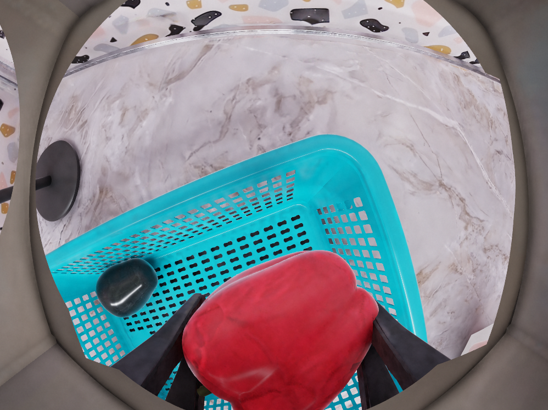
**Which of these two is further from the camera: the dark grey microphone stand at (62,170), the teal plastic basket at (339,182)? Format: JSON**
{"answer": "dark grey microphone stand"}

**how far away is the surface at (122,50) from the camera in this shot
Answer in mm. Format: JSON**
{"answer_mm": 272}

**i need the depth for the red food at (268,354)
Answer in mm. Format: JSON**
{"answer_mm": 59}

